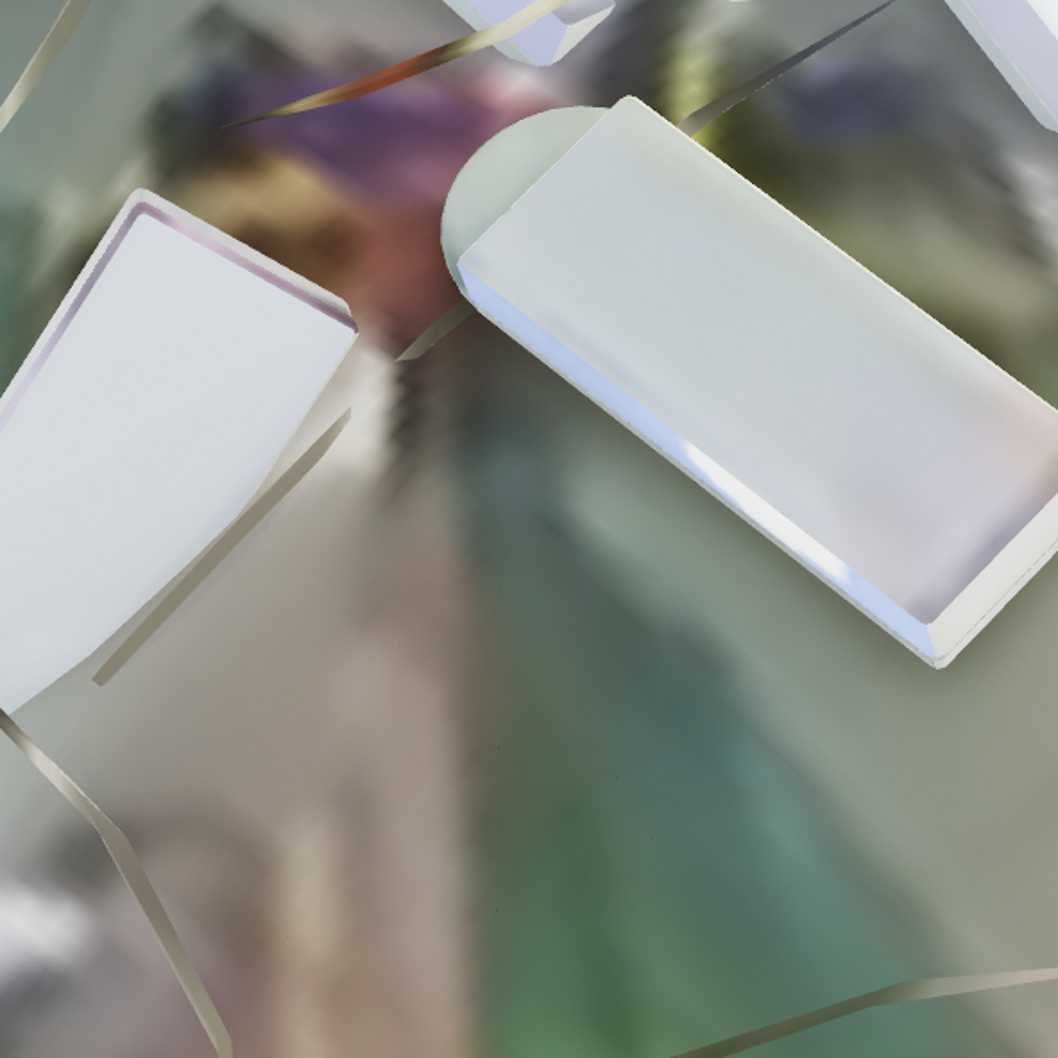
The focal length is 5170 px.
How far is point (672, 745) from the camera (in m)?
0.382
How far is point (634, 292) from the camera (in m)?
0.392
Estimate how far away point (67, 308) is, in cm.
39.8
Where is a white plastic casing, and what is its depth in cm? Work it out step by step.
Location: (656, 315)
Edge pixels: (679, 468), (847, 254)
Apparent size = sqrt((847 - 679)^2 + (468 - 254)^2) = 272 px
Physical size ≈ 2.1 cm
Depth = focal length * physical size / apparent size = 5170 * 2.1 / 272 = 39.9 cm
